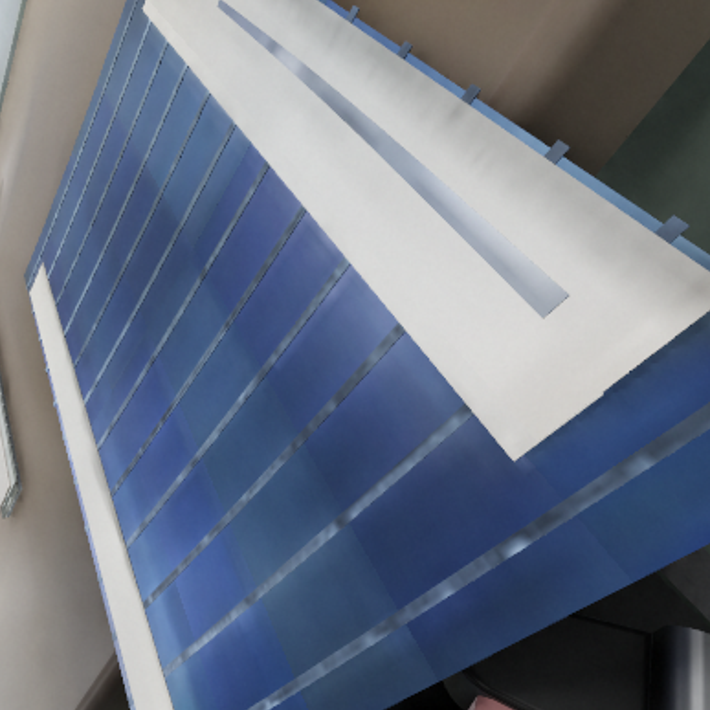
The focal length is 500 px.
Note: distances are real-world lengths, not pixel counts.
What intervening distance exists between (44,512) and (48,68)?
205 mm

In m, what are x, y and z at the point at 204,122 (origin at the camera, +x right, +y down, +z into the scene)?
(-0.040, -0.060, 0.126)

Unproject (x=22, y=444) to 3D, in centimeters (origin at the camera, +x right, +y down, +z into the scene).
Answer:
(-15.0, 4.0, 20.1)

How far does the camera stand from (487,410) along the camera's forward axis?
0.073m

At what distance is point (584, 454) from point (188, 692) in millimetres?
103

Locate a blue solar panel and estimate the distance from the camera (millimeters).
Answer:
[283, 199], 104 millimeters

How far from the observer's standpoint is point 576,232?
68mm

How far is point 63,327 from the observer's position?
175 mm

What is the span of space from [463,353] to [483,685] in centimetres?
5.1

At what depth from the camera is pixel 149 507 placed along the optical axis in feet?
0.415

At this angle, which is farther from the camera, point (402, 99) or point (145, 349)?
point (145, 349)

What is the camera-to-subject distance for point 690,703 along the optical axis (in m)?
0.074

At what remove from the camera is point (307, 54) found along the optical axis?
0.332 ft

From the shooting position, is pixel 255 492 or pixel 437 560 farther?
pixel 255 492

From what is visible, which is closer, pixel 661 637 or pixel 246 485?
pixel 661 637

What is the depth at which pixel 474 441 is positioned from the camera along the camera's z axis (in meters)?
0.075

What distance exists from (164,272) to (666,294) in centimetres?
11.3

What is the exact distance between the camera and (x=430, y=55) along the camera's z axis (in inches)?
3.46
